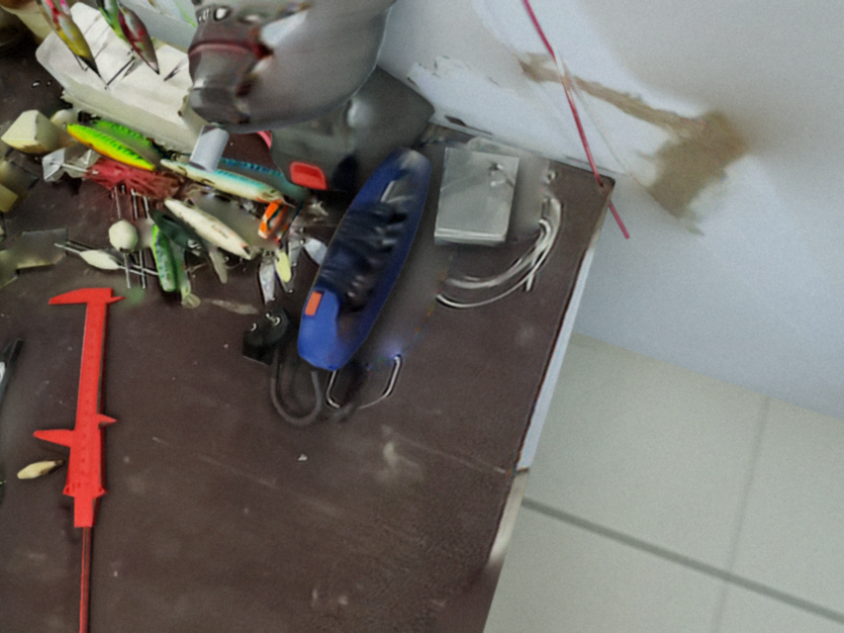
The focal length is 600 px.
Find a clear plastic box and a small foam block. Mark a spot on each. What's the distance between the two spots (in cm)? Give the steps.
Clear plastic box: pixel (463, 206), depth: about 53.7 cm
Small foam block: pixel (38, 133), depth: about 56.0 cm
Gap across the image: about 40.3 cm
Depth gap = 56.0 - 53.7 = 2.3 cm
Total distance = sqrt(gap across the image^2 + depth gap^2) = sqrt(40.3^2 + 2.3^2) = 40.4 cm
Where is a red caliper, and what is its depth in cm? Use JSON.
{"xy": [89, 486], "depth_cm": 50.0}
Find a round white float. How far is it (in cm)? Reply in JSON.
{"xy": [120, 234], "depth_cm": 53.9}
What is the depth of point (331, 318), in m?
0.477
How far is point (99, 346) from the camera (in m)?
0.530
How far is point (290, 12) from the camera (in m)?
0.360
